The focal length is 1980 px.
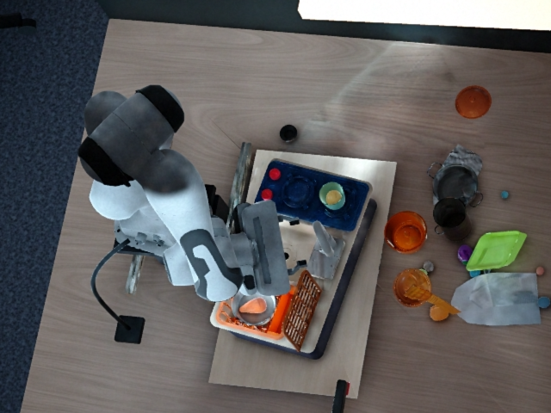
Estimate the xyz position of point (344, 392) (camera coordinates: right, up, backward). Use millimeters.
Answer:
(147, -395, -4201)

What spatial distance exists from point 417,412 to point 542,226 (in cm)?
48.3

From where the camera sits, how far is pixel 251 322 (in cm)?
425.1

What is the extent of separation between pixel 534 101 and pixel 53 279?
45.39 inches

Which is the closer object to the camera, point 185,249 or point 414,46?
point 185,249

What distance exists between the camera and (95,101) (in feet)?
12.411

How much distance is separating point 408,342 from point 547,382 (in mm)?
311

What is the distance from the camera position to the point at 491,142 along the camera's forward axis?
4.355 m

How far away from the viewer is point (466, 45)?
445.2 cm

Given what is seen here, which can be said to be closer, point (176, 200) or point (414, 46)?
point (176, 200)

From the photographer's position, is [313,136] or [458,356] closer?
[458,356]

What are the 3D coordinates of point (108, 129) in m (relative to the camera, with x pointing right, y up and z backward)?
(-0.309, 0.143, -3.686)

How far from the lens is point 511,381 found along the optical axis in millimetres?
4143

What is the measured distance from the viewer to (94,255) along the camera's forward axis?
4.506 m

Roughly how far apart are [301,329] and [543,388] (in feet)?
1.697

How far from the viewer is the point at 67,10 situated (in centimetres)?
564.9

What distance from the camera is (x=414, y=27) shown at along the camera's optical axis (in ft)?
14.497
